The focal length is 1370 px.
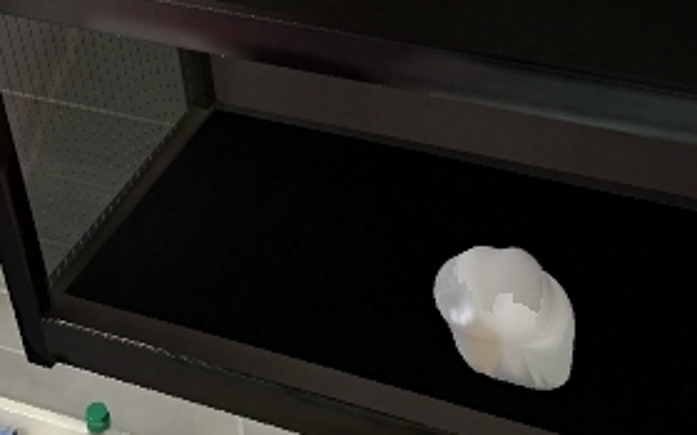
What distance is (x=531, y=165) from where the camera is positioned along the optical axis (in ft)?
4.049

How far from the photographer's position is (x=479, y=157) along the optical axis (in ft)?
4.089

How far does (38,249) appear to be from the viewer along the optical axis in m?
1.068

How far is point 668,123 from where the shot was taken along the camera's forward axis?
785mm
